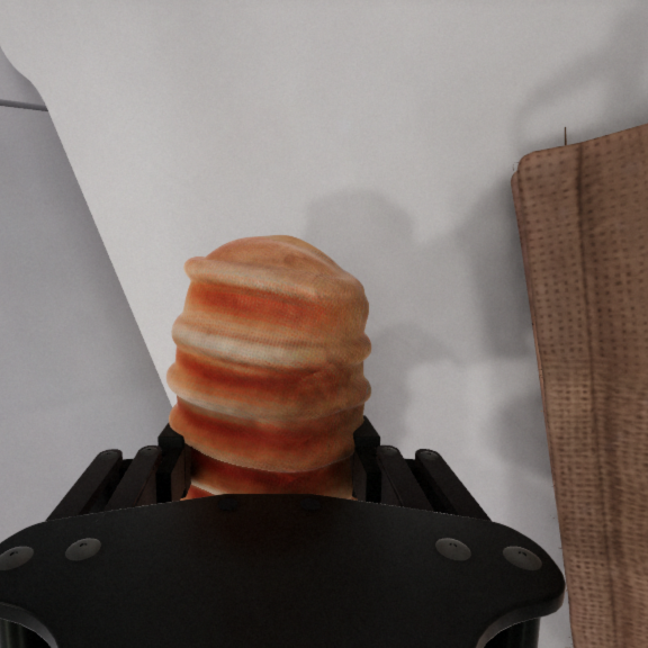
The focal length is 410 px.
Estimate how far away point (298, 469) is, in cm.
10.8
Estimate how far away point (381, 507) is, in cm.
7.7
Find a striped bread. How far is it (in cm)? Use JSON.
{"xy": [306, 354], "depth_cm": 10.1}
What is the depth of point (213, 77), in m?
0.206
